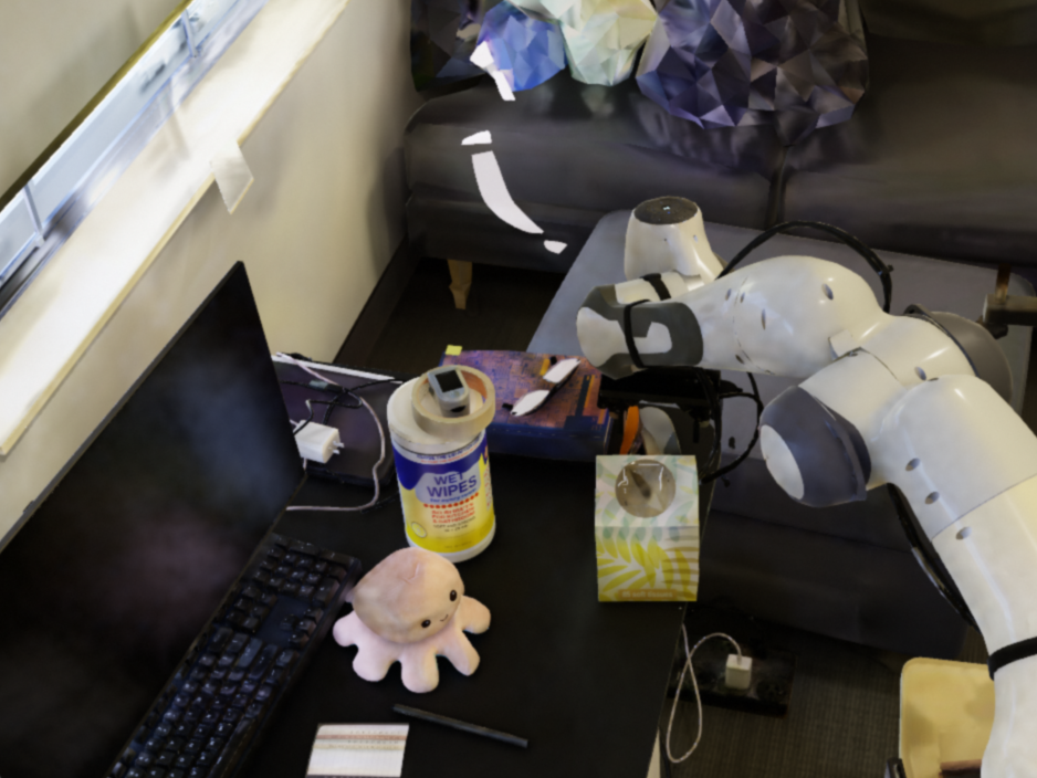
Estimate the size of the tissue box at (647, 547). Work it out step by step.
Physical size: about 16.7 cm
Edge pixels: (647, 455), (647, 601)
Apparent size = 601 - 455 = 146 px
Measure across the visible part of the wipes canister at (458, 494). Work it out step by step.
Physical size: about 10.5 cm
Edge pixels: (401, 500), (491, 491)
Apparent size = sqrt((491 - 401)^2 + (500 - 491)^2) = 90 px
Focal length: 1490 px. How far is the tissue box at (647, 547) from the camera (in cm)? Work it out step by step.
Depth = focal length * physical size / apparent size = 1490 * 16.7 / 146 = 170.4 cm
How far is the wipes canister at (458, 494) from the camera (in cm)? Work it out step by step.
Depth = focal length * physical size / apparent size = 1490 * 10.5 / 90 = 173.8 cm
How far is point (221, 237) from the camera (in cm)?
244.4
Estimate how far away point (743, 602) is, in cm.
254.5
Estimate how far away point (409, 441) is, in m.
1.636
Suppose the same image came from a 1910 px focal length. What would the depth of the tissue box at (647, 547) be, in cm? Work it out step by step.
Depth = focal length * physical size / apparent size = 1910 * 16.7 / 146 = 218.5 cm
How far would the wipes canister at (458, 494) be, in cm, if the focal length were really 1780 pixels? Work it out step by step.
Depth = focal length * physical size / apparent size = 1780 * 10.5 / 90 = 207.7 cm
